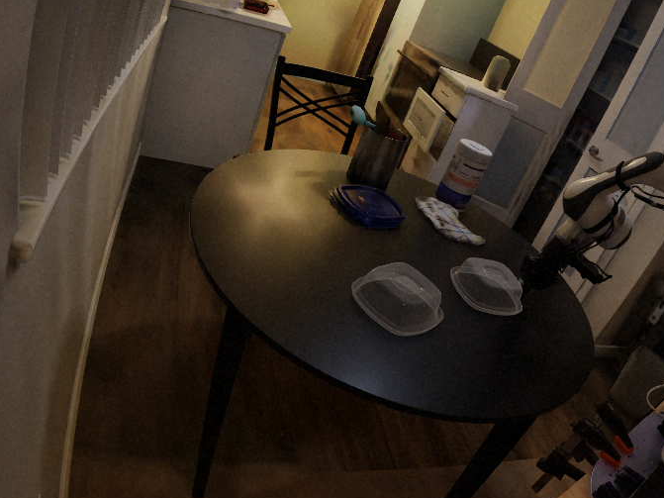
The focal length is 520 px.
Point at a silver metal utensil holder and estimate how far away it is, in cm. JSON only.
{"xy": [377, 162], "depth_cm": 142.3}
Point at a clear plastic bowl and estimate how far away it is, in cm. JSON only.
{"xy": [486, 282], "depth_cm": 115.5}
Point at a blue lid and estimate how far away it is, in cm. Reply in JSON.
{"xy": [376, 209], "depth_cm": 132.7}
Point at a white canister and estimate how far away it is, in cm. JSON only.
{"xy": [468, 176], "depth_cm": 153.4}
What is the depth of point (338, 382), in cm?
81.2
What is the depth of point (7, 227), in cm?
54.1
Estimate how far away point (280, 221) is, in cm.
114.6
